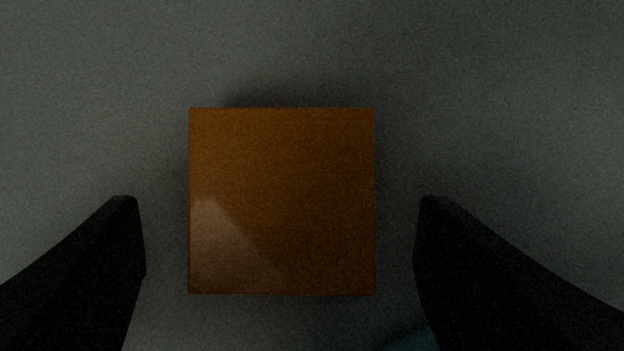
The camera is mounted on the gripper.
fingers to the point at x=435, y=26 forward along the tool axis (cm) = 4
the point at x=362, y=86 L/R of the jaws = right
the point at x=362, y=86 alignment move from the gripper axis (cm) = right by 2 and up by 2
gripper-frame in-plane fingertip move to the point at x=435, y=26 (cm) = right by 4 and up by 4
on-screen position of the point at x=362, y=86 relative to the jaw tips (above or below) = above
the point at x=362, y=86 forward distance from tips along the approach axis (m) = 0.04
